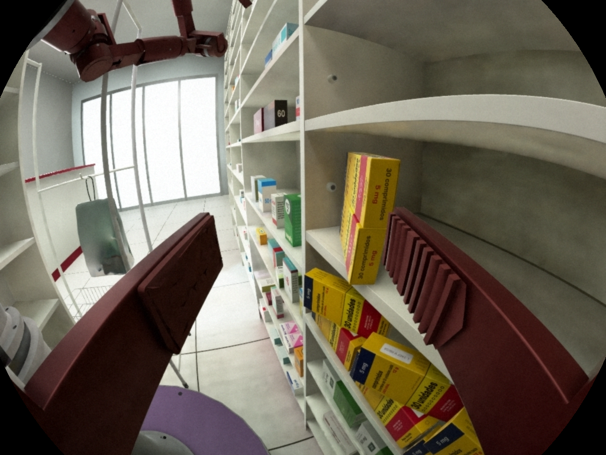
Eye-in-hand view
distance camera the surface at (281,112)
(in centimetres) No need to be exact.
40
distance camera the white teal box at (291,278)
(in centimetres) No need to be exact.
45
distance camera the blue white box at (266,184)
(in centimetres) No need to be exact.
60
distance camera the surface at (505,327)
(in centimetres) No need to be exact.
2
distance camera the surface at (322,254)
(in centimetres) No need to be exact.
26
distance camera the yellow medicine box at (363,251)
(in centimetres) No need to be exact.
17
What distance is the surface at (81,224) from the camera at? (in centimetres) No need to be exact.
43
